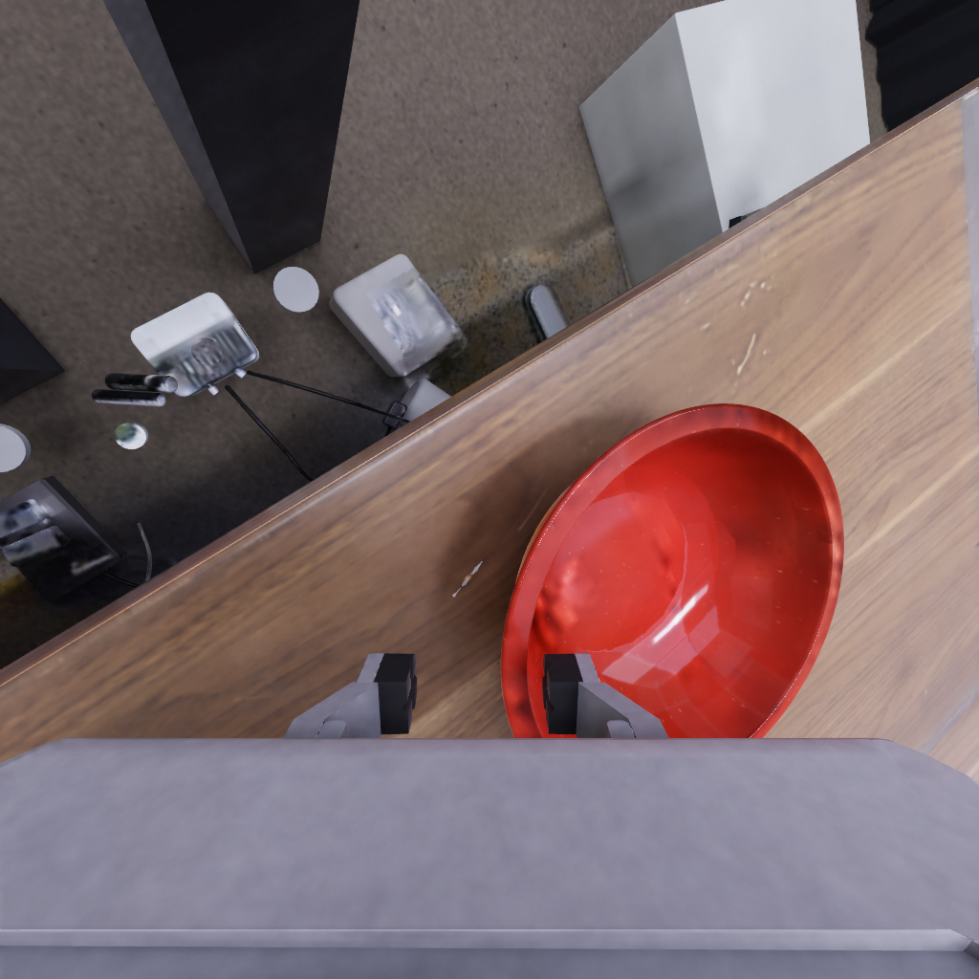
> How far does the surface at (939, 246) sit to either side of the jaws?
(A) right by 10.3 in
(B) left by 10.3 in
A
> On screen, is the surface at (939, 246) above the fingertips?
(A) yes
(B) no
A
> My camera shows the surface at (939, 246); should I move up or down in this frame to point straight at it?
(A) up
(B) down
A
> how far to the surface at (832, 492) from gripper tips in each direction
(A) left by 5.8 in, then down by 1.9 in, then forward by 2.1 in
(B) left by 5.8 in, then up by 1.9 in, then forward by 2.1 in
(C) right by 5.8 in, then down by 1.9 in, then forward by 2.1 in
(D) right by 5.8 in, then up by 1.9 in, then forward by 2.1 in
D
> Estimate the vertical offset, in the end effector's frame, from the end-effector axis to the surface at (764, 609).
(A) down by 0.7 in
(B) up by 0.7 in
A
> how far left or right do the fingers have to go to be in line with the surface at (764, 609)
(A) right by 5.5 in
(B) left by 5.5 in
A
